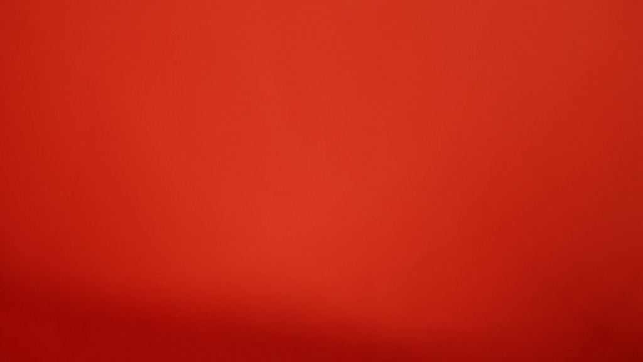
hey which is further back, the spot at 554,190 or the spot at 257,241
The spot at 257,241
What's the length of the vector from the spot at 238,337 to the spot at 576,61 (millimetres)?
76 millimeters
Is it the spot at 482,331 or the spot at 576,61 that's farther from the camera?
The spot at 482,331
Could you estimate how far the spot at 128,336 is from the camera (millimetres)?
107 millimeters
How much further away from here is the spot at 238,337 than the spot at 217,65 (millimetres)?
36 millimeters
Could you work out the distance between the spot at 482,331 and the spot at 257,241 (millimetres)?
39 millimeters
